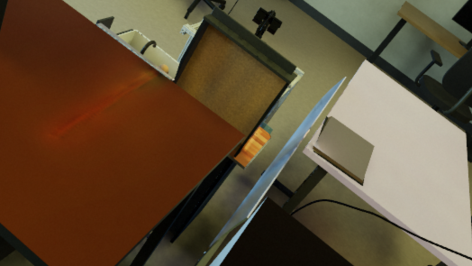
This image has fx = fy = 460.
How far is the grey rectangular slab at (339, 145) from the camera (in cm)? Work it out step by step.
Physical size ≈ 21.5 cm
Opposite edges: (320, 132), (368, 165)
Size in the image = √((368 - 320)² + (165 - 132)²) = 58 px
Distance = focal length · physical size / size in the image = 460 · 21.5 / 58 = 170.5 cm
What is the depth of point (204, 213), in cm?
214.6
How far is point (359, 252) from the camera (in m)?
2.510
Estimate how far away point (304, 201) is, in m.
2.604
